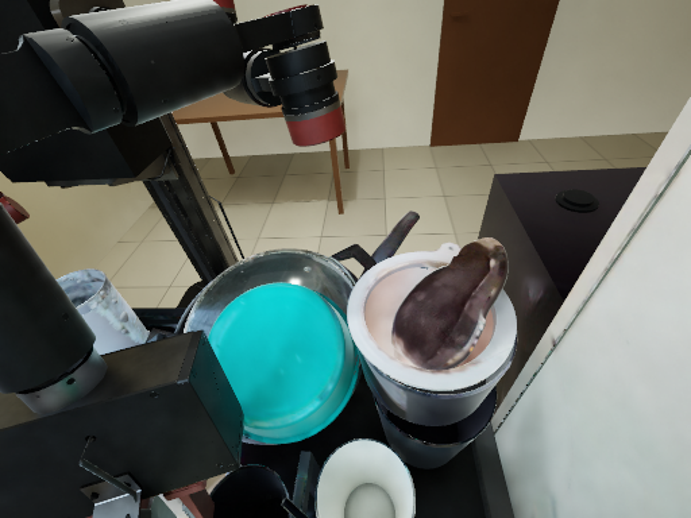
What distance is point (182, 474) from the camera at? 199mm.
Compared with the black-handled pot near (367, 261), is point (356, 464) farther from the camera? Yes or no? No.
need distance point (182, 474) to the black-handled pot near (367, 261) 291mm.
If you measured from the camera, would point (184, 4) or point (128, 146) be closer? Point (184, 4).
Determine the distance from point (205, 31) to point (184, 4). 21mm.
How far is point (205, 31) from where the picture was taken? 209mm.
